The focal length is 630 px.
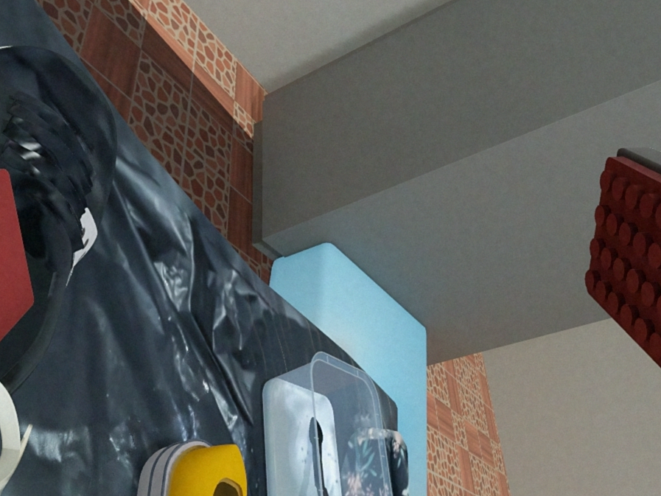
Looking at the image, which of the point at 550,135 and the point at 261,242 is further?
the point at 261,242

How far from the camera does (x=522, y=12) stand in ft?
4.246

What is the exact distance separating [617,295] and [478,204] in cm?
127.0

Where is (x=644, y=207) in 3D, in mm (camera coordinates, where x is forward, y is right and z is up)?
(80, 39, 5)

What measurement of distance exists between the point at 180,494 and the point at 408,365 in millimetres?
1248

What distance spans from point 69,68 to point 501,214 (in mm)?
1096

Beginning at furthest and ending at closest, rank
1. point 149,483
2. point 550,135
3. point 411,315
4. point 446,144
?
point 411,315, point 446,144, point 550,135, point 149,483

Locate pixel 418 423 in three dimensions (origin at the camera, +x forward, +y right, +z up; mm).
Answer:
(1522, 211, -422)

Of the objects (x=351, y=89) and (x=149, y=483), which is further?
(x=351, y=89)

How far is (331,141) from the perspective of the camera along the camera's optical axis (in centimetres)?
141.4

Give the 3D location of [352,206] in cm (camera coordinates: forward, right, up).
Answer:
(130.6, 4.6, 8.5)

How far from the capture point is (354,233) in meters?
1.390

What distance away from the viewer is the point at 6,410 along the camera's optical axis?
0.240 metres

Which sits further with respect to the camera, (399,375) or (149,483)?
(399,375)

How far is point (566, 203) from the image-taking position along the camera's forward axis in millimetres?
1338

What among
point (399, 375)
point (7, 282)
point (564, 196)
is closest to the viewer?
point (7, 282)

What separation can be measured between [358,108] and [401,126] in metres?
0.141

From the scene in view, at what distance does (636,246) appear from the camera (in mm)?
82

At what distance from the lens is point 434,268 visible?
60.35 inches

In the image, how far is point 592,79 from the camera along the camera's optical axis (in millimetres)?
1132

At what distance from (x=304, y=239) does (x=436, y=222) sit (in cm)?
29.0

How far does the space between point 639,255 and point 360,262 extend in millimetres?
1409

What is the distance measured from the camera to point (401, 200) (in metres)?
1.297
